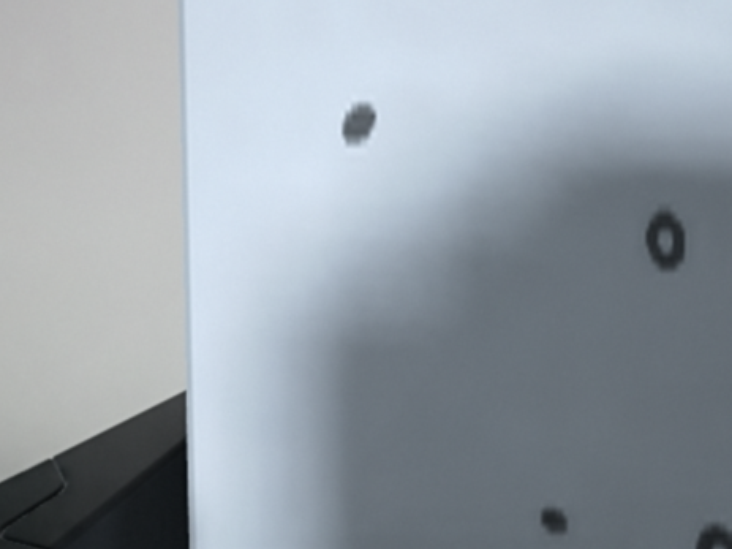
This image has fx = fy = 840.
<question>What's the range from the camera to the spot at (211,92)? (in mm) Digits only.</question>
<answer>71</answer>
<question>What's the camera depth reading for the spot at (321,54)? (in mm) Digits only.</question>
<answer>70</answer>
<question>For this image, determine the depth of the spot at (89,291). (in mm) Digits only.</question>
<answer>258</answer>
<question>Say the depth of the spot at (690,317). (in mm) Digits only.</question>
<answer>68</answer>
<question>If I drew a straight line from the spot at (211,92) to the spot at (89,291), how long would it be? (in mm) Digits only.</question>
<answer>201</answer>
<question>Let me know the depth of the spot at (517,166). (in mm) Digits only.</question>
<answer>69</answer>
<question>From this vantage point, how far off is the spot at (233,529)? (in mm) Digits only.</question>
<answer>70</answer>
